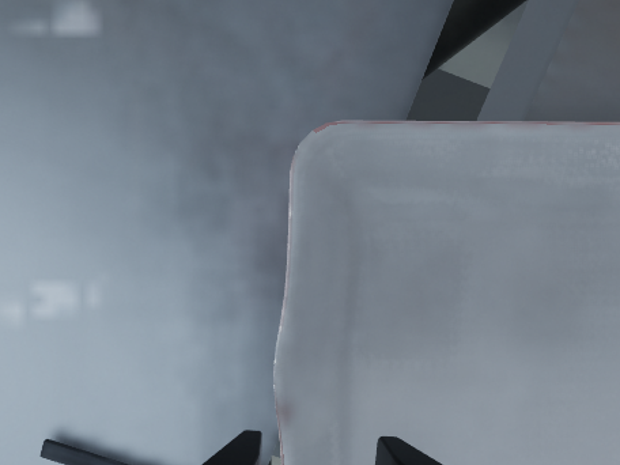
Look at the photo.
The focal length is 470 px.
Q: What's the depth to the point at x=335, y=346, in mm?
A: 134 mm.
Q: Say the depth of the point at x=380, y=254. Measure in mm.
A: 136 mm.
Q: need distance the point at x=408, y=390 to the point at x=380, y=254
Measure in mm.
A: 43 mm.
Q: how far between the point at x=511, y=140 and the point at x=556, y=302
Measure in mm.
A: 49 mm.
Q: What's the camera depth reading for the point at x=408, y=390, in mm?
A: 139 mm.
